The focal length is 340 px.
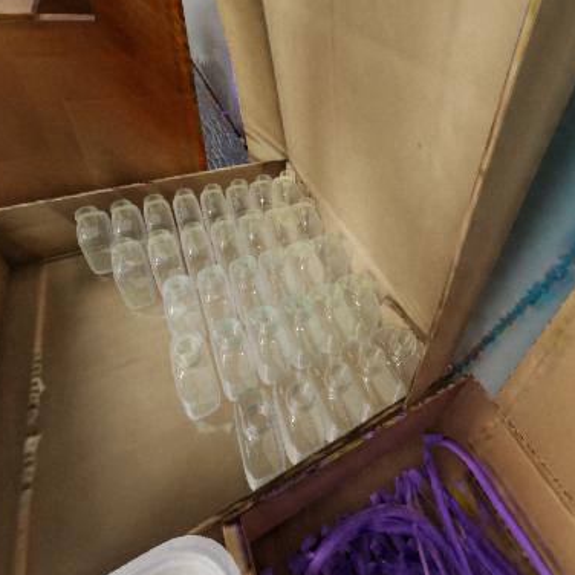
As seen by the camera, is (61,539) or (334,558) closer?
(334,558)

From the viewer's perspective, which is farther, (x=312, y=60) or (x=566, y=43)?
(x=312, y=60)

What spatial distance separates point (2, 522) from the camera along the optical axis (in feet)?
0.640

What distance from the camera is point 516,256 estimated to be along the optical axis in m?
0.109

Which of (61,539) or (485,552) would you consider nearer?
(485,552)

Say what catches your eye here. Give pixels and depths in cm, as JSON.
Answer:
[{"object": "empty flask", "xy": [204, 386], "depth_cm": 18.5}]

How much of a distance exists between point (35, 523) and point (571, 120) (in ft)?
0.827

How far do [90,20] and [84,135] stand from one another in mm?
71

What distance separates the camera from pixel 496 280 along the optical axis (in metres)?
0.122

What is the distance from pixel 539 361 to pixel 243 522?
114 mm

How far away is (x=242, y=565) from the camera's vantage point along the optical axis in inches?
5.15

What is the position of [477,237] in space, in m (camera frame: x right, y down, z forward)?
(0.046, -0.013, 0.072)

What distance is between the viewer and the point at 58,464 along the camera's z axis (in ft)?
0.675

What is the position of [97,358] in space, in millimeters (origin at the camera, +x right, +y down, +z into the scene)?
(-100, 28, 235)

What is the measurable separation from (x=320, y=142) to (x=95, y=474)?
0.649ft

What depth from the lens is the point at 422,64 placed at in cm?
8.5

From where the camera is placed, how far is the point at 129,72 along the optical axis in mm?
207

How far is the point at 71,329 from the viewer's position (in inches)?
9.72
